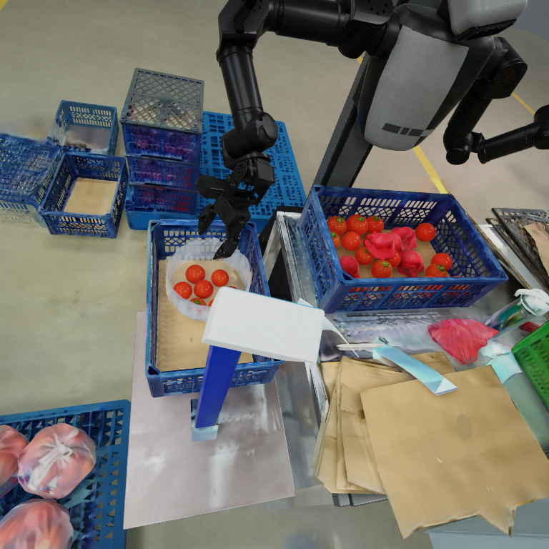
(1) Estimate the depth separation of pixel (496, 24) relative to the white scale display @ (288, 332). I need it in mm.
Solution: About 380 mm
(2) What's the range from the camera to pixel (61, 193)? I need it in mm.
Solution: About 1903 mm
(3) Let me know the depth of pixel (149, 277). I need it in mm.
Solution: About 921 mm
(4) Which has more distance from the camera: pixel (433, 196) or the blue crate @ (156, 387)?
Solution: Pixel (433, 196)
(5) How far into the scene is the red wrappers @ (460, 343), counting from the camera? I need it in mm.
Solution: About 925 mm
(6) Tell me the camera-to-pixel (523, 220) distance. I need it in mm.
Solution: About 1389 mm
